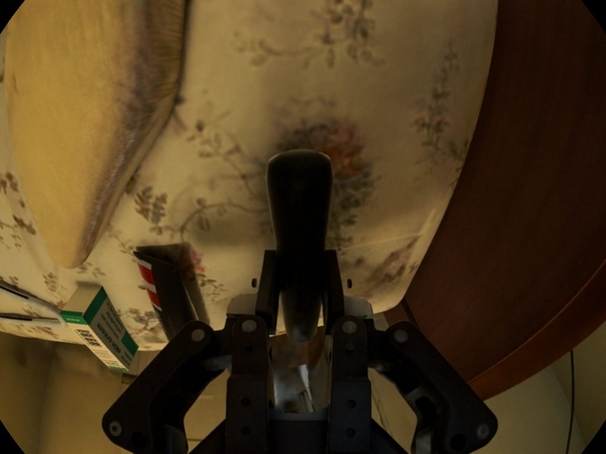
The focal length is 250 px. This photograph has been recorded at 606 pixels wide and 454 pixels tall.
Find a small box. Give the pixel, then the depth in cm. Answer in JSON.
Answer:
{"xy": [96, 315], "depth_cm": 13.2}

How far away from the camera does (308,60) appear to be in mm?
83

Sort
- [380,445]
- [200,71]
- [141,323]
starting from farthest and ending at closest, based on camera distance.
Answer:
[141,323]
[200,71]
[380,445]

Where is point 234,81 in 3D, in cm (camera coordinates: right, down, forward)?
(-2.7, -5.7, 8.3)

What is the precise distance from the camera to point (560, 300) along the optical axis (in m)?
0.078

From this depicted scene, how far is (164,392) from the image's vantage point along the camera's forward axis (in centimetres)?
6.0

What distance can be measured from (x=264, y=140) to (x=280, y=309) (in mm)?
142

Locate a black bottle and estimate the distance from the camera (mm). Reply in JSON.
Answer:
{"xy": [297, 194], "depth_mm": 82}

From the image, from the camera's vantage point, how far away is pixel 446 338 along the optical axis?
186 mm

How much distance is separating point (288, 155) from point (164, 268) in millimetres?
95

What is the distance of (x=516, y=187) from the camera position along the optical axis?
10.9 cm

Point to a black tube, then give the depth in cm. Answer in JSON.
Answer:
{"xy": [160, 278], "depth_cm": 12.5}

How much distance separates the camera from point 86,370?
995mm

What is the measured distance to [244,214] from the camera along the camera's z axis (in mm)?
131

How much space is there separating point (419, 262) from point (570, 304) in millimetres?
140

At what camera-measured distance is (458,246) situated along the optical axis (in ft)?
0.559

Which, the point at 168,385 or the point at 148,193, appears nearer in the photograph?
the point at 168,385

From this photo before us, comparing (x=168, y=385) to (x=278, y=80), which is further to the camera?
(x=278, y=80)

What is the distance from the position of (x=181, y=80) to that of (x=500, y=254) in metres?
0.201

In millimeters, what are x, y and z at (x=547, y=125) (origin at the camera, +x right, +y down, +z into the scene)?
(130, -54, 77)
